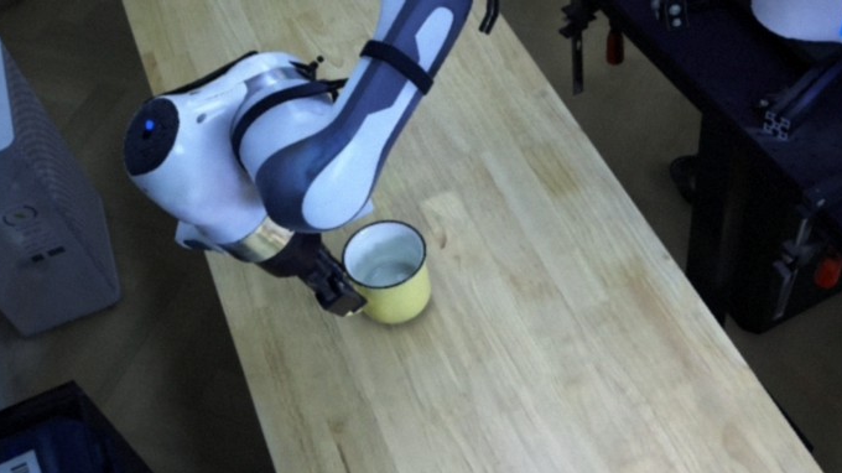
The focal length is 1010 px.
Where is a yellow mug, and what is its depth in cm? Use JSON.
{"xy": [401, 289], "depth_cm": 111.9}
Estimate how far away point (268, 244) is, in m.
0.950
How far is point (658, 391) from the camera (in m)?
1.082
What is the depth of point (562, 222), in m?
1.234
